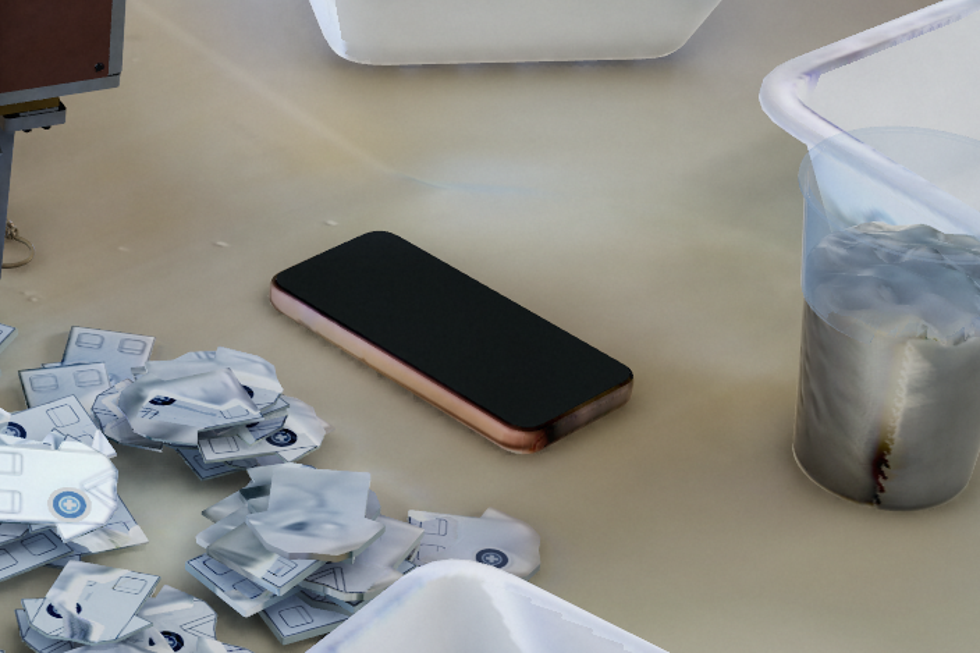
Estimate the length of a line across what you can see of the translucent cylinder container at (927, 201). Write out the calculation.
Actual size ≈ 14.9 cm
Edges: (923, 509), (931, 129)
Apparent size = √((931 − 923)² + (509 − 129)²) = 380 px
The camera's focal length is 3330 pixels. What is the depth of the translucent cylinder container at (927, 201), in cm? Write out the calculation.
Depth = focal length × actual size / apparent size = 3330 × 14.9 / 380 = 130.6 cm
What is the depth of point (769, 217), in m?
1.486
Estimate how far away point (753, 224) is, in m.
1.479
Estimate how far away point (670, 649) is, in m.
1.210
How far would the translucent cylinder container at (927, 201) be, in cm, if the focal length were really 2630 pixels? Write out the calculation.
Depth = focal length × actual size / apparent size = 2630 × 14.9 / 380 = 103.1 cm
